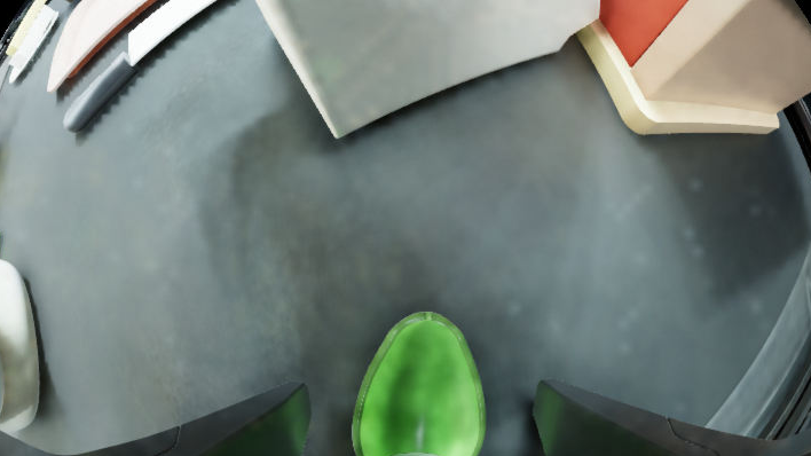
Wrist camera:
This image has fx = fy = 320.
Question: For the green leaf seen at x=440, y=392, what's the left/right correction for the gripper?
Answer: Just about 0.005 m right.

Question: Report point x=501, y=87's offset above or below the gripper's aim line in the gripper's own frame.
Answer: Point x=501, y=87 is 0.091 m up.

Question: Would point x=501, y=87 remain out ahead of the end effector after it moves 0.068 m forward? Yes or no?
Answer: No

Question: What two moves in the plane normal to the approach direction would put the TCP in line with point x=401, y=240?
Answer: Shift 0.006 m left and 0.038 m up.

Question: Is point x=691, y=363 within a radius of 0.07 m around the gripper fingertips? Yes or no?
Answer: No

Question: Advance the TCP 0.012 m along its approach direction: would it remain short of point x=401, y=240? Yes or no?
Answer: Yes

